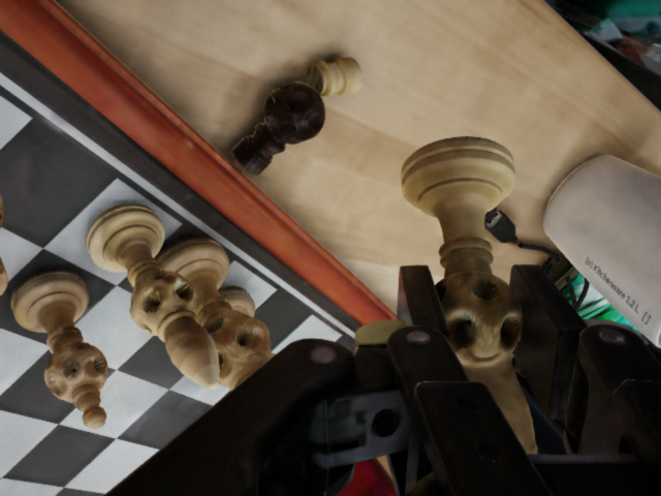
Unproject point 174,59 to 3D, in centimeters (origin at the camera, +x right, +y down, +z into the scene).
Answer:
(-6.1, -7.3, 25.0)

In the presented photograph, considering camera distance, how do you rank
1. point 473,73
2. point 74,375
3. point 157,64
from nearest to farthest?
point 74,375 → point 157,64 → point 473,73

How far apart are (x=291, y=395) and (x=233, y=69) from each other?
0.193 m

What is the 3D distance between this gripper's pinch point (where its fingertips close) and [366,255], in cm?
23.3

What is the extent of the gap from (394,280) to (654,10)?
152.1 cm

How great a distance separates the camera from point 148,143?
0.245 meters

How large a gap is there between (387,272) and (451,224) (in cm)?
25.8

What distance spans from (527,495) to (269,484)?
55mm

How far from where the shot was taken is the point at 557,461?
94 millimetres

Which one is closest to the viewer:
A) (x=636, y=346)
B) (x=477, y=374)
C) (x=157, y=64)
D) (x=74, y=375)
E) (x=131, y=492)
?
(x=131, y=492)

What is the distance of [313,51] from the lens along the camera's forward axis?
0.283 metres

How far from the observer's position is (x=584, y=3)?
1.759 m

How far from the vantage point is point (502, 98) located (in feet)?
1.229

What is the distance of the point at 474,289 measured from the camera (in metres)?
0.155

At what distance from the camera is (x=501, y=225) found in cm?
44.7

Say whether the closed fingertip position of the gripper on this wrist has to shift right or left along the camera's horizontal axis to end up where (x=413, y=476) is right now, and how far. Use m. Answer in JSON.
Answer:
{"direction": "left", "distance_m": 0.022}

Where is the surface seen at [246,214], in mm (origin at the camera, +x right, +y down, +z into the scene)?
(-38, -15, 296)

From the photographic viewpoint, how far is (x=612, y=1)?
1.686 m

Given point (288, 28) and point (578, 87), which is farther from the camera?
point (578, 87)

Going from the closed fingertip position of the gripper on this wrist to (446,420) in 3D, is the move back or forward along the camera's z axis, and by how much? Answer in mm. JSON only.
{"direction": "back", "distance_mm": 78}

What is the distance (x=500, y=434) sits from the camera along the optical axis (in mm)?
88

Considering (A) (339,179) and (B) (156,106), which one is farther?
(A) (339,179)

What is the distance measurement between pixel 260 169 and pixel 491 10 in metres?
0.145

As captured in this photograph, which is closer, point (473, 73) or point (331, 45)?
point (331, 45)

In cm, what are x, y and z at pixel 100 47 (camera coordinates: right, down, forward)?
(-7.8, -6.8, 21.9)

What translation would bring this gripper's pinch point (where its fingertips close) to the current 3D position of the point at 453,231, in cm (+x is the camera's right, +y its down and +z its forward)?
(-0.3, -1.7, -0.2)

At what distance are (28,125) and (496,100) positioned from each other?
0.255 metres
